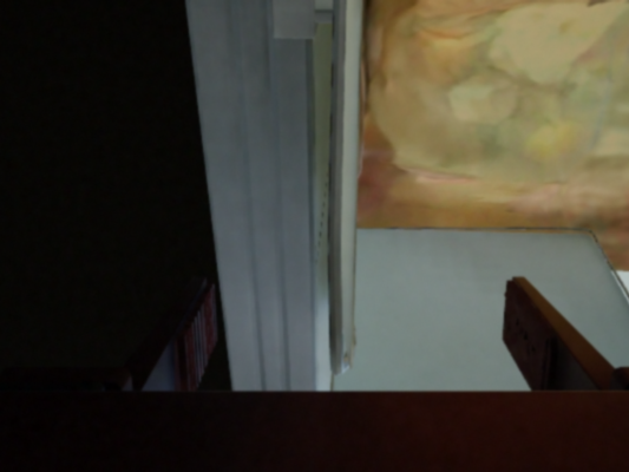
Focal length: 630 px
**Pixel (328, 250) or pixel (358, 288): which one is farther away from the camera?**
Pixel (358, 288).

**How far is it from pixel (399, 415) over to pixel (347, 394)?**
Around 0.4 inches.

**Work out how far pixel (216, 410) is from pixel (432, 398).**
Around 1.5 inches.

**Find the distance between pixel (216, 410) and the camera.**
Around 4.3 inches.

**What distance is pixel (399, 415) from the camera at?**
Around 4.1 inches.

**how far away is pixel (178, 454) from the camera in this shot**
Around 3.8 inches.

